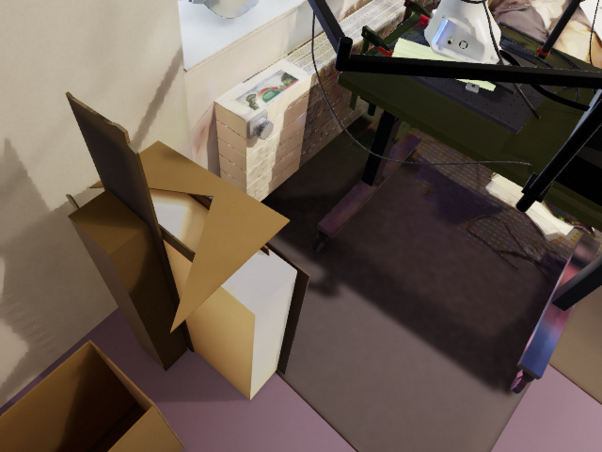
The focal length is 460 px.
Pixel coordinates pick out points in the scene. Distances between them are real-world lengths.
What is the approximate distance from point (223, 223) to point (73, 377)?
1.612 feet

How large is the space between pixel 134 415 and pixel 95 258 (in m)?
0.65

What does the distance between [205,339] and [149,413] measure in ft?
1.32

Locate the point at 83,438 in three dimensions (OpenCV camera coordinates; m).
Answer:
(-0.596, 0.581, 1.248)

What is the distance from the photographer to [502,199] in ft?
6.70

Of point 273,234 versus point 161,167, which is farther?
point 161,167

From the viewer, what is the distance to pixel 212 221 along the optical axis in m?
0.94

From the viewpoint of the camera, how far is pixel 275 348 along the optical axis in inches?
50.28

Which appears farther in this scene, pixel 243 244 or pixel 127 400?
pixel 127 400

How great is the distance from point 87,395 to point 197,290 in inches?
20.49

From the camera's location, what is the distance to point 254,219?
3.117ft

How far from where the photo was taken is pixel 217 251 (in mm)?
899

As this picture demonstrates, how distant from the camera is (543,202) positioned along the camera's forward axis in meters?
2.02

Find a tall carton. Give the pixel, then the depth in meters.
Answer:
[113, 229], 0.901 meters

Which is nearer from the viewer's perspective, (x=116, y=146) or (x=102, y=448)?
(x=116, y=146)

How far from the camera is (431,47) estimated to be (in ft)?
4.14

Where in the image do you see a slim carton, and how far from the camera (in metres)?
[248, 309], 0.893 metres

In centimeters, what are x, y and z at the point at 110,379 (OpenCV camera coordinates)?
(-48.8, 39.2, 116.8)

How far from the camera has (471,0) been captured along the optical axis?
1.15 m
